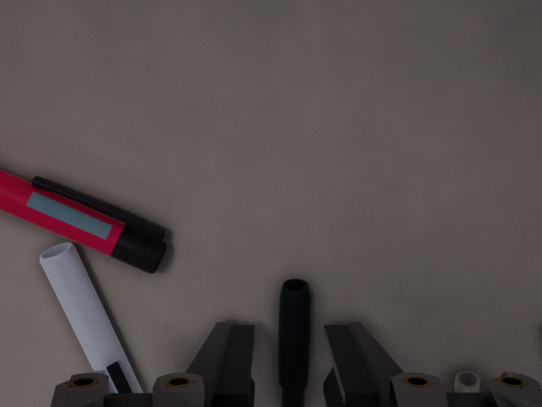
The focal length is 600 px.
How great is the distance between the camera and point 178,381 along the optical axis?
0.415 ft

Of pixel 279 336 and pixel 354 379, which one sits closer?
pixel 354 379

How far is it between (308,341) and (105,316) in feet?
0.212

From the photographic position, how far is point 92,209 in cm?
17.7

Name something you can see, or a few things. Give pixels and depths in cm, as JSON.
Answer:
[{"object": "pink writing instrument barrel", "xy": [64, 221], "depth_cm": 17.1}]

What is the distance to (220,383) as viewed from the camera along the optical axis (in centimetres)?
13.9

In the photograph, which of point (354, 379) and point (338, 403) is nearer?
point (354, 379)

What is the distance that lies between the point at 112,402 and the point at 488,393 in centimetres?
7.8

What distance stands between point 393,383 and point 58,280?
4.13 inches

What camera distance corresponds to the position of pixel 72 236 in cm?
17.3

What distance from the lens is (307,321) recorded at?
0.615 feet

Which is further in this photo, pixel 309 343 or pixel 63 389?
pixel 309 343

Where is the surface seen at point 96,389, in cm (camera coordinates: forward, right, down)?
(12.1, -3.5, 3.7)

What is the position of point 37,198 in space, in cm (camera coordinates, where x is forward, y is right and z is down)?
(17.0, -6.6, -0.2)

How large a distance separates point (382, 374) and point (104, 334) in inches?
3.59

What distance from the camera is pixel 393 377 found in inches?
5.00

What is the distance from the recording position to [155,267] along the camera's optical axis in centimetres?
17.7

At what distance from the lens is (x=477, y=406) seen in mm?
123
